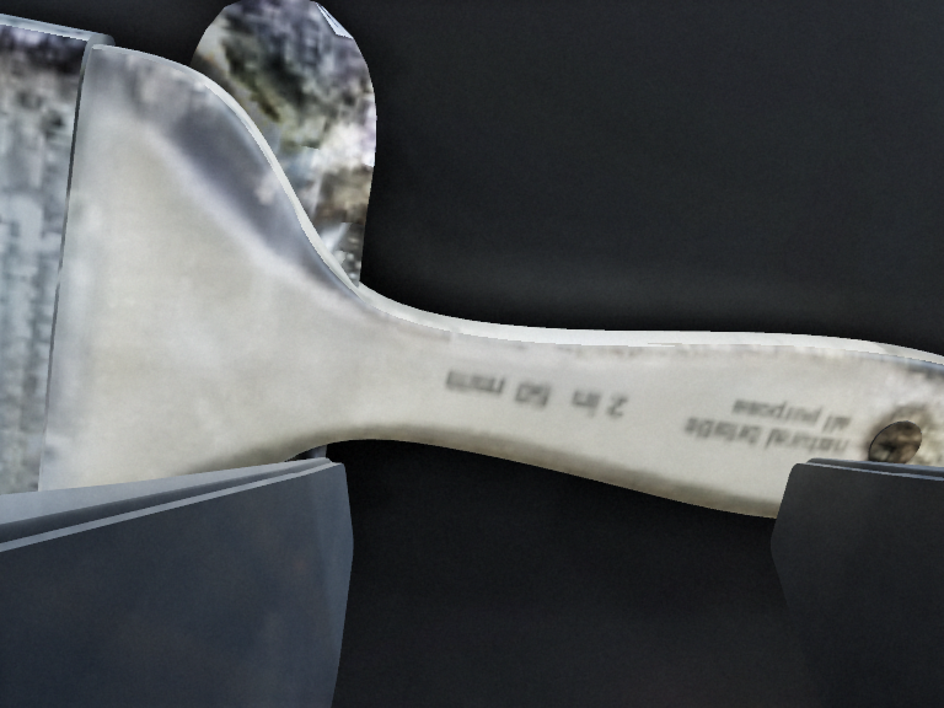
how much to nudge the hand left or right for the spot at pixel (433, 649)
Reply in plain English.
My estimate is 14 mm to the left.
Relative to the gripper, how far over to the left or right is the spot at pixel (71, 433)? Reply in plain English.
About 50 mm to the left, I think.
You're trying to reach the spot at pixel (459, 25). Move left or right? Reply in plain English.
Should be left.
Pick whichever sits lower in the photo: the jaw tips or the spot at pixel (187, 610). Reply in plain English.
The spot at pixel (187, 610) is lower in the photo.
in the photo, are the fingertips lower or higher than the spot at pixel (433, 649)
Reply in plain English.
The fingertips are higher in the photo.
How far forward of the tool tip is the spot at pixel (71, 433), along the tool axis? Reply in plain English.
I'd say 10 mm.
